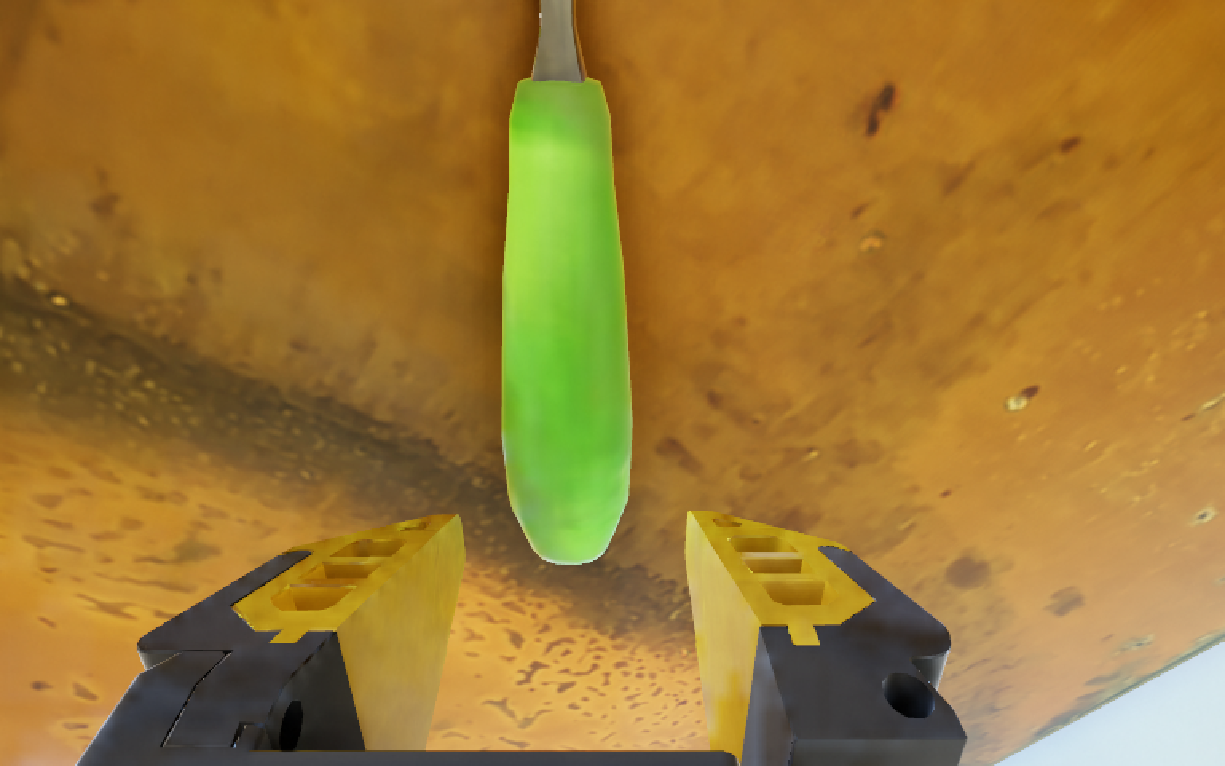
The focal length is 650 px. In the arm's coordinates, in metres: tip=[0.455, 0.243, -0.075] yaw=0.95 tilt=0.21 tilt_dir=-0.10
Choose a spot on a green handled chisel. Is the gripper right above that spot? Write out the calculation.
Green handled chisel: at (554, 106)
Where the gripper would land: (573, 498)
Gap right in the image ≈ 0.000 m
Gap up in the image ≈ 0.090 m
Image right, in the arm's axes = (cos(yaw), sin(yaw)) = (cos(0.95), sin(0.95)) = (0.582, 0.813)
Image up, in the arm's axes = (-sin(yaw), cos(yaw)) = (-0.813, 0.582)
Move = gap right · image right + gap up · image up = 0.000 · (0.582, 0.813) + 0.090 · (-0.813, 0.582) = (-0.073, 0.052) m
New position = tip + move = (0.455, 0.243) + (-0.073, 0.052) = (0.382, 0.295) m
Distance to move = √((-0.073)² + 0.052²) = 0.090 m
Lined up (within 0.02 m)? 0.090 ≥ 0.02, so no
